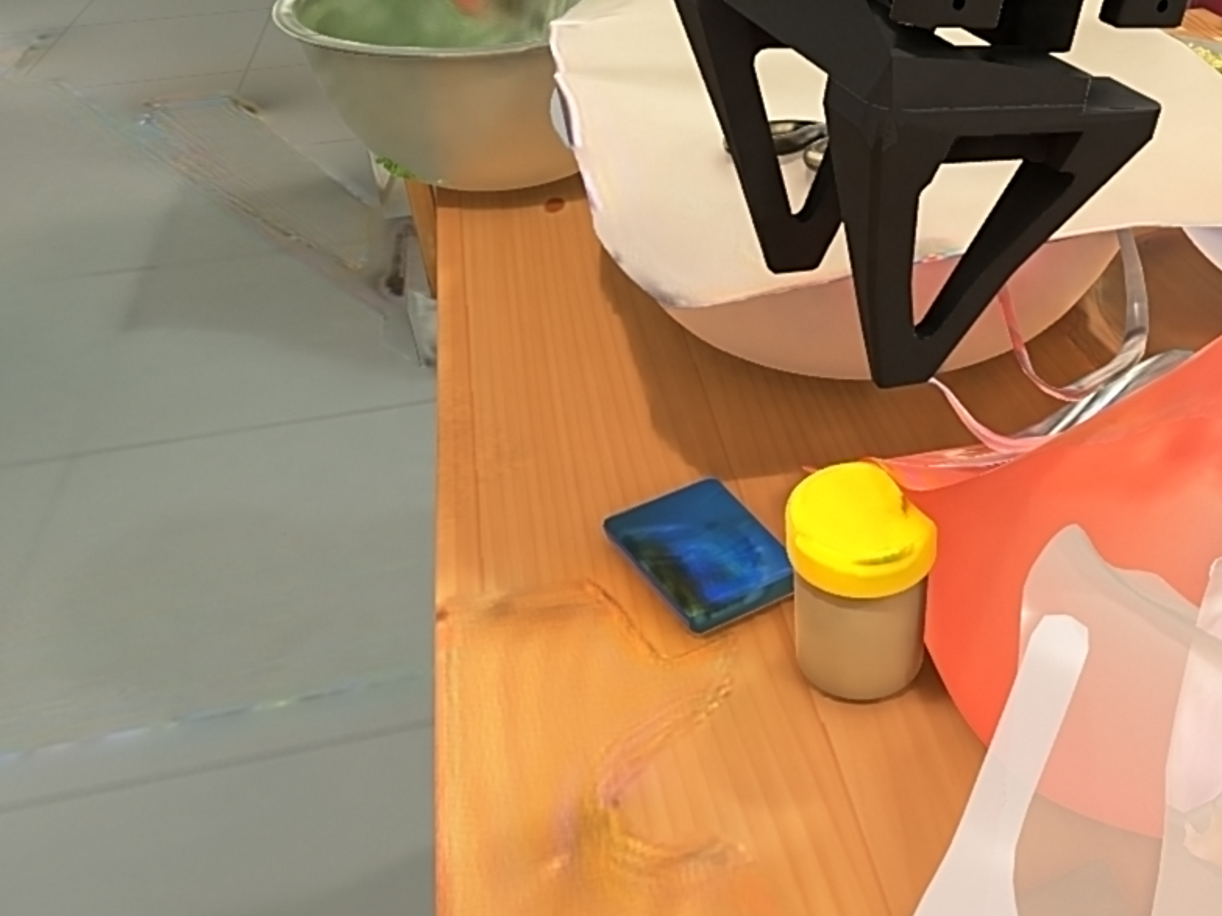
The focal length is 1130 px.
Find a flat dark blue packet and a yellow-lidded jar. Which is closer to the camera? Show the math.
Flat dark blue packet: pixel (726, 546), depth ≈ 39.0 cm
Yellow-lidded jar: pixel (865, 537), depth ≈ 31.8 cm
Compare the depths: 31.8 < 39.0
Closer: yellow-lidded jar
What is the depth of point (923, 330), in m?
0.25
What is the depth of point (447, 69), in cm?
56.7
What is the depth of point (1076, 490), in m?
0.28
